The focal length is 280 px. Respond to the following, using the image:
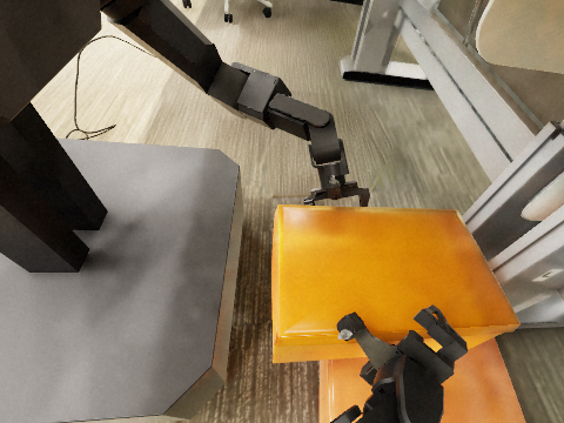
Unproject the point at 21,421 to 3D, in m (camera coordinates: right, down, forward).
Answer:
(-0.356, 0.292, 0.446)

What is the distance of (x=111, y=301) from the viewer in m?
0.550

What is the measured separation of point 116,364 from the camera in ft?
1.603

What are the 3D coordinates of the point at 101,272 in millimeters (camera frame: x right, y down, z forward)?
(-333, 114, 584)

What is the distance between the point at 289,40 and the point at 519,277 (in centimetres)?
195.9

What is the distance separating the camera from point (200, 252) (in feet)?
2.023

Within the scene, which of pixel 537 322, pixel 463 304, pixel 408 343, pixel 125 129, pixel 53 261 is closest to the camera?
pixel 408 343

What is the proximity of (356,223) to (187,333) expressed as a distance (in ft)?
1.185

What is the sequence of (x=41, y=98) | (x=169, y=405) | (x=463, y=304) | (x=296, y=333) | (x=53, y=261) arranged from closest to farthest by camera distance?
1. (x=296, y=333)
2. (x=463, y=304)
3. (x=169, y=405)
4. (x=53, y=261)
5. (x=41, y=98)

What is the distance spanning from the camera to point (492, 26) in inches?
9.24

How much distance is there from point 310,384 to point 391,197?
727mm

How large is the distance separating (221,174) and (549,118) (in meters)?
0.951

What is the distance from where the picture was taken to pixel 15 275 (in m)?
0.576

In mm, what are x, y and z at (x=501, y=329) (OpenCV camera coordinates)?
(362, 193, 415)

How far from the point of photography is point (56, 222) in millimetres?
523

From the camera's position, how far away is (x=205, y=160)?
0.785 meters

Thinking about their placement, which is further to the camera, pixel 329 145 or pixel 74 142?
pixel 74 142

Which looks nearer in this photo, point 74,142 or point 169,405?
point 169,405

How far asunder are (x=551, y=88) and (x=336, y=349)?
946mm

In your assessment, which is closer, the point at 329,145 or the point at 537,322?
the point at 329,145

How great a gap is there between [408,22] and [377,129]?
509mm

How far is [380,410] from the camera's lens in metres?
0.255

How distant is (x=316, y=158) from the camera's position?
0.592 meters
